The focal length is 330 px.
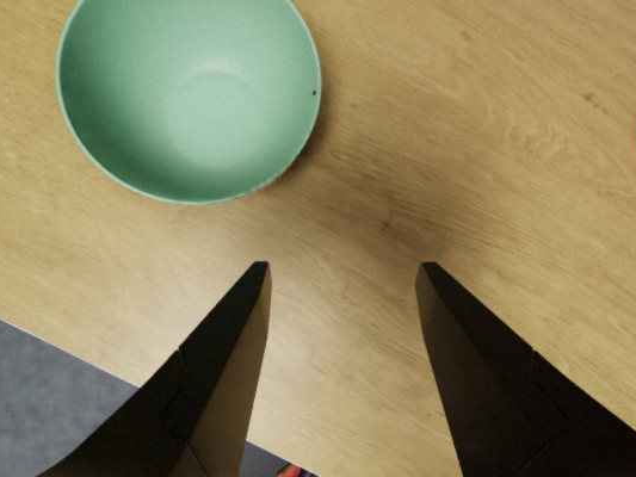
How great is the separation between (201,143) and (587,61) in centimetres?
34.0

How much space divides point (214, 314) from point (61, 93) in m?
0.187

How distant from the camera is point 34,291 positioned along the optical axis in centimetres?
24.4

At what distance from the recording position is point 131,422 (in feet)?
0.167

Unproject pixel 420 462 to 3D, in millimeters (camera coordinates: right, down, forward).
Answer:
(83, 181, 269)

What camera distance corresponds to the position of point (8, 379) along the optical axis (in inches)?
42.25

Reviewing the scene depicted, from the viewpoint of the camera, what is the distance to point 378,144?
272mm

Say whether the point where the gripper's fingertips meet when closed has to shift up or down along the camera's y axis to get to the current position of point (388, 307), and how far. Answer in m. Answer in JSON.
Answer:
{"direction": "down", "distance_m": 0.045}

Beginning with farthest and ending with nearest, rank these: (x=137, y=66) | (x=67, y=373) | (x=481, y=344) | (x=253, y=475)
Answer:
(x=67, y=373) → (x=253, y=475) → (x=137, y=66) → (x=481, y=344)

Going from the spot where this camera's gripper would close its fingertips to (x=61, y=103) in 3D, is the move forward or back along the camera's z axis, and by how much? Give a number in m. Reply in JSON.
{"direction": "forward", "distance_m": 0.085}

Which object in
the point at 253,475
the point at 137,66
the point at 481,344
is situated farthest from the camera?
the point at 253,475

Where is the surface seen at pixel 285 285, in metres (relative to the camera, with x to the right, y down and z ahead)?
(-0.025, 0.037, 0.262)

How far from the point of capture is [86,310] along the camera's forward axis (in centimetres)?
24.7

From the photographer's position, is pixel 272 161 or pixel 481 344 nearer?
pixel 481 344

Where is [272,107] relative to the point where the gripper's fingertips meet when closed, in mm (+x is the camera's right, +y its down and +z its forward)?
(-42, -111, 159)

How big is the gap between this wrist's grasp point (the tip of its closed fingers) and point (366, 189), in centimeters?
18.3

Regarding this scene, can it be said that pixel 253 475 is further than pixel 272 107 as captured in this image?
Yes

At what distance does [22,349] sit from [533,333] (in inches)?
55.75

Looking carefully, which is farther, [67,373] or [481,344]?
[67,373]

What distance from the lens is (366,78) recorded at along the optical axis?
0.893 feet

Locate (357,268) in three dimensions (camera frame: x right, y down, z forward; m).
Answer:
(0.032, 0.024, 0.268)

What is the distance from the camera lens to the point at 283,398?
0.260m

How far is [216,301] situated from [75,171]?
0.142 m

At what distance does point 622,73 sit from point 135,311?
1.506ft

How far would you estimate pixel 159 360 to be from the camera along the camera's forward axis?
0.825 ft

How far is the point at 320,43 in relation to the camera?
26.9 cm

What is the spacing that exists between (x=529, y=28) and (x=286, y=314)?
321 millimetres
